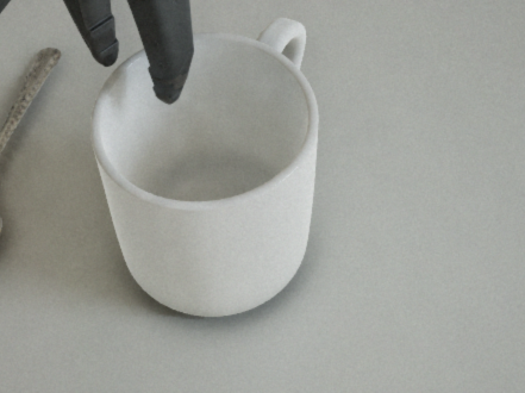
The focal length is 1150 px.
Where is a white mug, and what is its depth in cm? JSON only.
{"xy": [166, 169], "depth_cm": 51.0}
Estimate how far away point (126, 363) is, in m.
0.472
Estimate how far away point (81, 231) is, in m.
0.512
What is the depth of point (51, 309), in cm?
49.0
